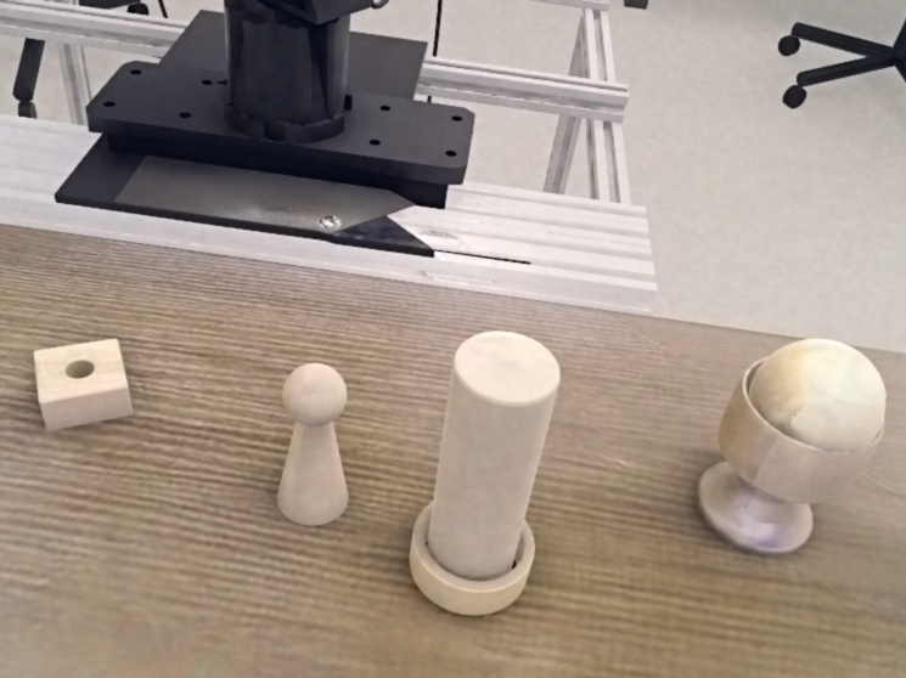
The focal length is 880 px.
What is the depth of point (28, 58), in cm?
185.5
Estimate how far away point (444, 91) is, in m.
0.605
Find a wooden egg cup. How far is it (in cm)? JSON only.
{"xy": [755, 469], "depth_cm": 28.9}
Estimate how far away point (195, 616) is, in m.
0.273
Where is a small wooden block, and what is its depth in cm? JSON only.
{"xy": [99, 382], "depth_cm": 32.0}
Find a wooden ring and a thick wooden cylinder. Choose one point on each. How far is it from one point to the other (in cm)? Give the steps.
Wooden ring: pixel (443, 587), depth ≈ 27.5 cm
Thick wooden cylinder: pixel (480, 531), depth ≈ 26.1 cm
Difference in the image plane ≈ 2.3 cm
Depth difference = 27.5 − 26.1 = 1.4 cm
Straight-line distance = √(difference in the image plane² + depth difference²) = √(2.3² + 1.4²) = 2.7 cm
